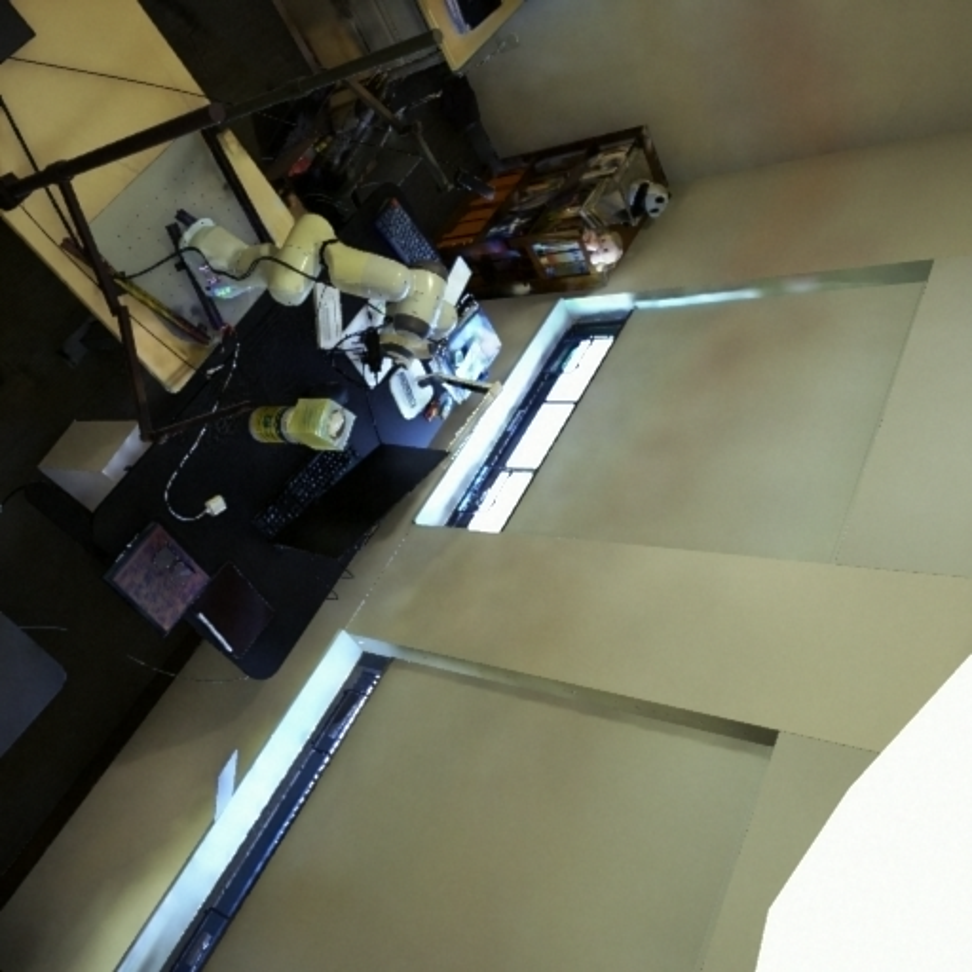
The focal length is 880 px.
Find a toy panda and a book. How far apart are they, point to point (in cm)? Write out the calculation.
Toy panda: at (650, 202), depth ≈ 368.7 cm
Book: at (168, 610), depth ≈ 242.2 cm
Difference across the image ≈ 218.8 cm
Depth difference = 368.7 - 242.2 = 126.5 cm
Straight-line distance = √(difference across the image² + depth difference²) = √(218.8² + 126.5²) = 252.7 cm
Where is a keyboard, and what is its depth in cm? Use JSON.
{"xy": [403, 240], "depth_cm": 306.0}
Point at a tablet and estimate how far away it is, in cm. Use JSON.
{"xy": [238, 617], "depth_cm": 264.7}
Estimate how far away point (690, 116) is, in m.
3.810
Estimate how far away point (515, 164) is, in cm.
440.3
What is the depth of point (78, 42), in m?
2.180
